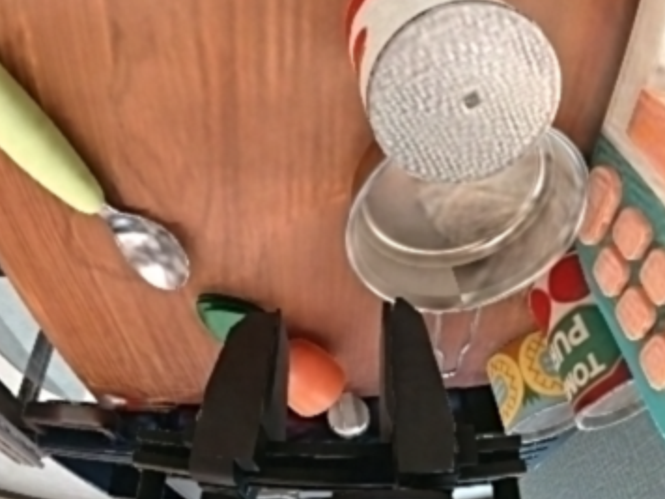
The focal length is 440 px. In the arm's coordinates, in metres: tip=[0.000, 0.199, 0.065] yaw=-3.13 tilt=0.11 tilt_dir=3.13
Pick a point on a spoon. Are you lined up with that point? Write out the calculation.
Spoon: pixel (165, 258)
Where the gripper would land: (322, 193)
Gap right in the picture ≈ -0.074 m
Gap up in the picture ≈ -0.025 m
Picture right, in the arm's axes = (cos(yaw), sin(yaw)) = (cos(-3.13), sin(-3.13)) = (-1.000, -0.012)
Picture up, in the arm's axes = (-sin(yaw), cos(yaw)) = (0.012, -1.000)
Move = gap right × picture right + gap up × picture up = -0.074 × (-1.000, -0.012) + (-0.025) × (0.012, -1.000) = (0.074, 0.026) m
Goal = tip + move = (0.000, 0.199) + (0.074, 0.026) = (0.074, 0.225) m
Length of the move = √(0.074² + 0.026²) = 0.078 m
Lined up (within 0.02 m)? 0.078 ≥ 0.02, so no
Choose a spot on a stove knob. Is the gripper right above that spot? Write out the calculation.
Stove knob: pixel (355, 413)
Where the gripper would land: (322, 193)
Gap right in the picture ≈ 0.010 m
Gap up in the picture ≈ -0.170 m
Picture right, in the arm's axes = (cos(yaw), sin(yaw)) = (cos(-3.13), sin(-3.13)) = (-1.000, -0.012)
Picture up, in the arm's axes = (-sin(yaw), cos(yaw)) = (0.012, -1.000)
Move = gap right × picture right + gap up × picture up = 0.010 × (-1.000, -0.012) + (-0.170) × (0.012, -1.000) = (-0.012, 0.170) m
Goal = tip + move = (0.000, 0.199) + (-0.012, 0.170) = (-0.012, 0.369) m
Length of the move = √((-0.012)² + 0.170²) = 0.170 m
Lined up (within 0.02 m)? 0.170 ≥ 0.02, so no
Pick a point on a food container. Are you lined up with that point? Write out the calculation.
Food container: pixel (449, 62)
Where the gripper would land: (322, 193)
Gap right in the picture ≈ 0.027 m
Gap up in the picture ≈ 0.077 m
Picture right, in the arm's axes = (cos(yaw), sin(yaw)) = (cos(-3.13), sin(-3.13)) = (-1.000, -0.012)
Picture up, in the arm's axes = (-sin(yaw), cos(yaw)) = (0.012, -1.000)
Move = gap right × picture right + gap up × picture up = 0.027 × (-1.000, -0.012) + 0.077 × (0.012, -1.000) = (-0.026, -0.077) m
Goal = tip + move = (0.000, 0.199) + (-0.026, -0.077) = (-0.026, 0.122) m
Length of the move = √((-0.026)² + (-0.077)²) = 0.081 m
Lined up (within 0.02 m)? 0.081 ≥ 0.02, so no
